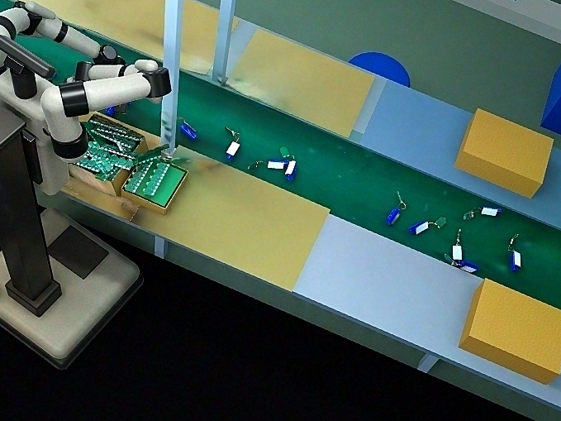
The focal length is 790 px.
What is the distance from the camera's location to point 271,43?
10.051 ft

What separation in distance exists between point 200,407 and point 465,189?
1.300m

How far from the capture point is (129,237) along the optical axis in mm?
3381

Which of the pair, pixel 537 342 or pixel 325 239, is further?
pixel 325 239

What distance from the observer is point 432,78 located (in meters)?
4.133

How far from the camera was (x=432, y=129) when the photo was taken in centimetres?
296.6

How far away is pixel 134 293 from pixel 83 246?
0.913 ft

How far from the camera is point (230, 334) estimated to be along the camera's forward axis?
10.547ft

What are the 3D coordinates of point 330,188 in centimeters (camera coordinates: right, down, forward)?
(17.7, -7.8, 277.0)

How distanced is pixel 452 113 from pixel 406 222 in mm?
540

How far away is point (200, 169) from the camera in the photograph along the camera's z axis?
2713 millimetres

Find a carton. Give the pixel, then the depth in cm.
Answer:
(133,198), 259.0 cm

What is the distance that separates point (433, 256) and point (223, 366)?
990 mm

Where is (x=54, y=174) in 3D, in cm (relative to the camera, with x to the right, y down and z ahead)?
(-67.6, -10.6, 236.4)

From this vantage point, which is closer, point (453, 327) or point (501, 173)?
point (453, 327)

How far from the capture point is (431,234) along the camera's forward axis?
2.734 meters

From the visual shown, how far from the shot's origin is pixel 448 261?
268.0 centimetres

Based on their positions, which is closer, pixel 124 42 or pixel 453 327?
pixel 453 327
